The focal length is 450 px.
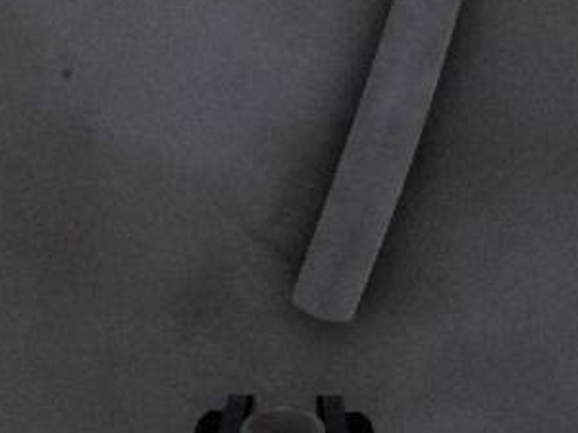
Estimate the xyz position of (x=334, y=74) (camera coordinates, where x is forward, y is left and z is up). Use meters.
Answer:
(0.132, -0.014, 0.043)

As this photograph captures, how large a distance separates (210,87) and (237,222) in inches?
1.69

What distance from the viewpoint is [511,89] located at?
131 mm

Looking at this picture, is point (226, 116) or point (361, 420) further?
point (226, 116)

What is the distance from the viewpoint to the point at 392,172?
119 mm

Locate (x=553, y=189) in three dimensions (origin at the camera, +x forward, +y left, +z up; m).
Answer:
(0.137, -0.090, 0.006)

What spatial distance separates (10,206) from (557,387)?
21.9cm

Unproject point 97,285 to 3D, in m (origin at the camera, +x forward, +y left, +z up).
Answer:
(0.151, 0.067, -0.026)

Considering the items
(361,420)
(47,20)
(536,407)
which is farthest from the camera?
(536,407)

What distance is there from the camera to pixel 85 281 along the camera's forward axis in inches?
5.93

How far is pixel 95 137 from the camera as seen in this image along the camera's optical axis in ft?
0.460

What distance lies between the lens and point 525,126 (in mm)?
133

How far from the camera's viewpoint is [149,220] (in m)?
0.145

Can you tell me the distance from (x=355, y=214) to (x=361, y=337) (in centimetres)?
5.1

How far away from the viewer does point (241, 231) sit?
5.66 inches

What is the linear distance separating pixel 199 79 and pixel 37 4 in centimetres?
6.9

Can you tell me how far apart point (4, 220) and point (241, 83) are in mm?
103

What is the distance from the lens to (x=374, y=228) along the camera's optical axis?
0.122 meters

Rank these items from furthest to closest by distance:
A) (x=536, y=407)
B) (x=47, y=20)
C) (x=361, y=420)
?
(x=536, y=407)
(x=47, y=20)
(x=361, y=420)

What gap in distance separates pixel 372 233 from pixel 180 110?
0.229ft

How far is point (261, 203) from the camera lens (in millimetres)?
142

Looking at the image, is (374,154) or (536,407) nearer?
(374,154)

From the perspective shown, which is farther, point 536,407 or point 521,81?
point 536,407
